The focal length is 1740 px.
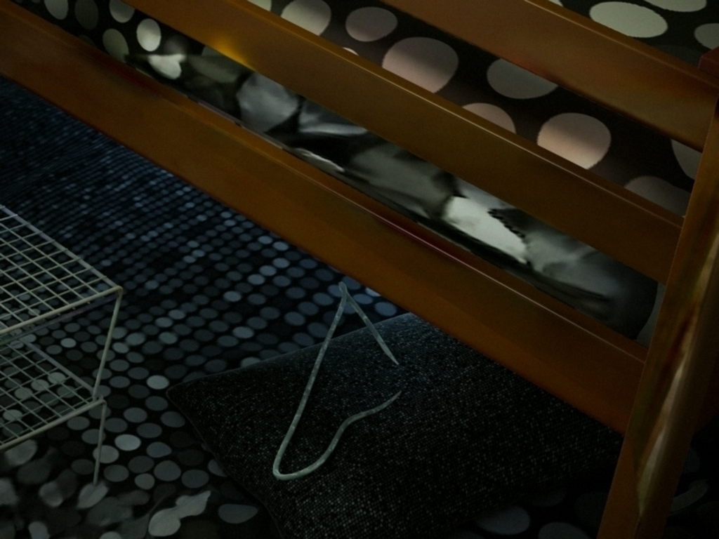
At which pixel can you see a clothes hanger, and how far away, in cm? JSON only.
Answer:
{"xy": [352, 302], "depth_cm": 274.8}

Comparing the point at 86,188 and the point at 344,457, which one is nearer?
the point at 344,457

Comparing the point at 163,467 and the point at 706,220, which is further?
the point at 163,467

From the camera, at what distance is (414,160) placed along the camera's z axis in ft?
6.000

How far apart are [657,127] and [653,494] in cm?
38.6

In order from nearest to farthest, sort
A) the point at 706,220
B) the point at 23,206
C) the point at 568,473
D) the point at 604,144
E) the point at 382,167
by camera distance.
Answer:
the point at 706,220, the point at 604,144, the point at 382,167, the point at 568,473, the point at 23,206

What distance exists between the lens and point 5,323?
2802 mm

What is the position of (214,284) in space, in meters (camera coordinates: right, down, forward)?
(-0.247, 0.026, 2.953)

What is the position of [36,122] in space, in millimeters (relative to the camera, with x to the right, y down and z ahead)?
(-612, -278, 3286)

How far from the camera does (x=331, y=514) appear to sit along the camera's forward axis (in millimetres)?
2387

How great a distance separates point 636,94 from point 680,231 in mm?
136

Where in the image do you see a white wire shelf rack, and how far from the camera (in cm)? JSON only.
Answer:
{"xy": [91, 405], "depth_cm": 242.5}

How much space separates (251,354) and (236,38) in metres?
0.974

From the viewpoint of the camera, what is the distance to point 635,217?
164.0 centimetres

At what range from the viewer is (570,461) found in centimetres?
262.1

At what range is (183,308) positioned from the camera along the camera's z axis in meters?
2.889

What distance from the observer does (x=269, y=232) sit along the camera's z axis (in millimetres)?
3106

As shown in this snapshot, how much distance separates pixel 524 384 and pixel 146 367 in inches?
23.72

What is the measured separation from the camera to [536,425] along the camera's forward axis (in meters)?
2.589
